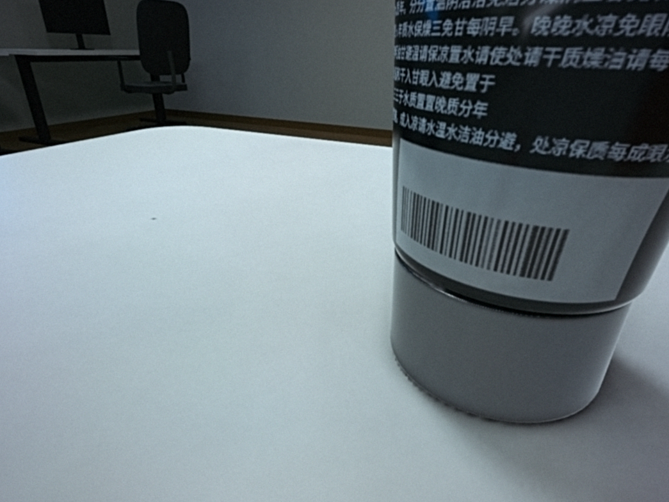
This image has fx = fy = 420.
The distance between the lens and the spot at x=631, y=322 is 4.1 in.
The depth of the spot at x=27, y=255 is 5.5 in.
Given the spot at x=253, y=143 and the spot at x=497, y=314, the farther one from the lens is the spot at x=253, y=143.
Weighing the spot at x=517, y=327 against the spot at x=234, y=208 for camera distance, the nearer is the spot at x=517, y=327.
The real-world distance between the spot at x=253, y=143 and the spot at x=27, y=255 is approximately 7.0 in.
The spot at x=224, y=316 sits 4.2 in from the camera.
